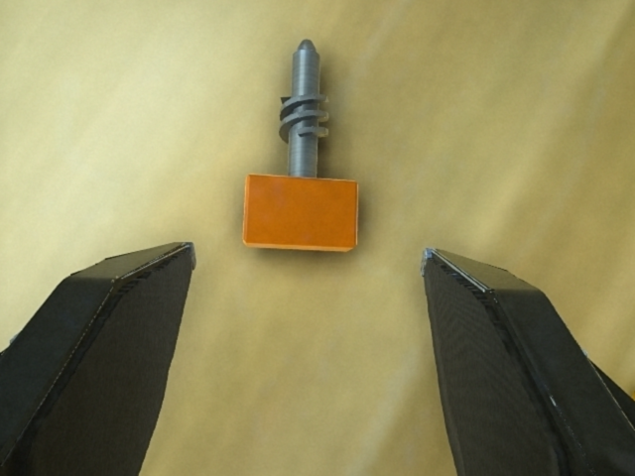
Of point (106, 232) and point (138, 260), the lower depth value goes to point (138, 260).
Looking through the camera, point (333, 218) is about 10 centimeters away.
From point (215, 44) to the screw @ (279, 205) it is 5 centimeters.
The camera sees the screw @ (279, 205) at a depth of 10 centimeters.
In this image, the depth of point (236, 434) is roughly 11 centimeters.
In camera coordinates, point (529, 17) has a depth of 12 centimeters.
The depth of point (215, 44) is 12 centimeters.
In this image, the depth of point (375, 45) is roughly 12 centimeters.
